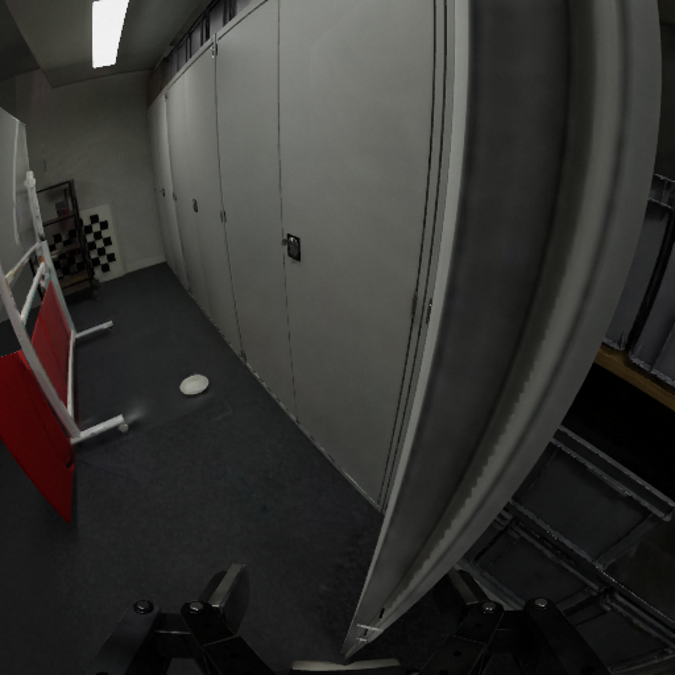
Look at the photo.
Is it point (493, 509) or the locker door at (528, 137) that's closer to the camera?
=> The locker door at (528, 137)
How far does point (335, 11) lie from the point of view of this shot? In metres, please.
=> Around 0.574 m
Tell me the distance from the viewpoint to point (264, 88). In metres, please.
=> Around 0.942 m
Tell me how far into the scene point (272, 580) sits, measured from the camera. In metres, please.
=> Around 1.034 m
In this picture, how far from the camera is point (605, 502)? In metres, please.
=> Around 0.519 m
